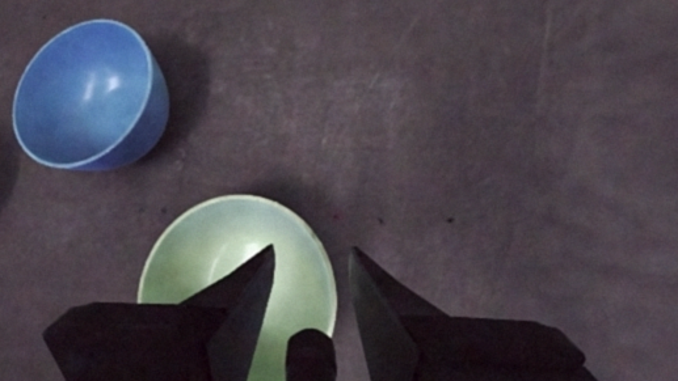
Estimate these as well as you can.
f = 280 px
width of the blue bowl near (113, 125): 0.13 metres
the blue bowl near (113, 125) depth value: 0.28 metres
